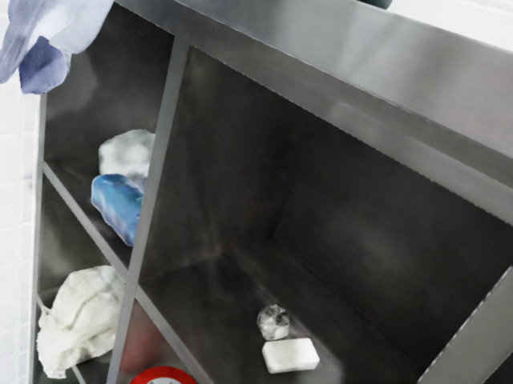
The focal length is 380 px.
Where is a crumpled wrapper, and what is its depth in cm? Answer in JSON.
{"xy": [268, 318], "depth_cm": 37.7}
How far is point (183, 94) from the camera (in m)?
0.292
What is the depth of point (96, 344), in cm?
56.1
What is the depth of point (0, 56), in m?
0.277
